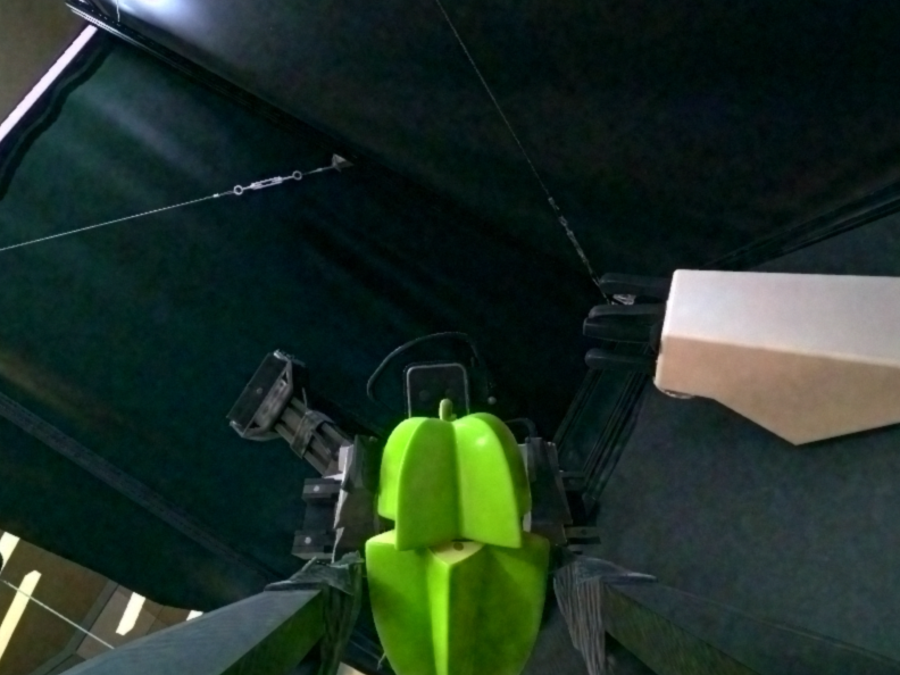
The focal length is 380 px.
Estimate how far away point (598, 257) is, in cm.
64.9
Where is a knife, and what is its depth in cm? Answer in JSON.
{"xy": [626, 282], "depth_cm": 30.4}
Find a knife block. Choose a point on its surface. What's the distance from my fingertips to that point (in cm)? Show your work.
Where the fingertips would meet: at (457, 563), depth ≈ 10.7 cm
Knife block: at (859, 363), depth ≈ 20.4 cm
Forward = object depth − fingertip depth = 20.4 − 10.7 = 9.7 cm
Right of the fingertips ≈ 22.2 cm
Down from the fingertips ≈ -4.9 cm
Straight-line distance = √(forward² + right² + down²) = √(9.7² + 22.2² + (-4.9)²) = 24.7 cm
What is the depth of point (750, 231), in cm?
43.2
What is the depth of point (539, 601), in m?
0.097
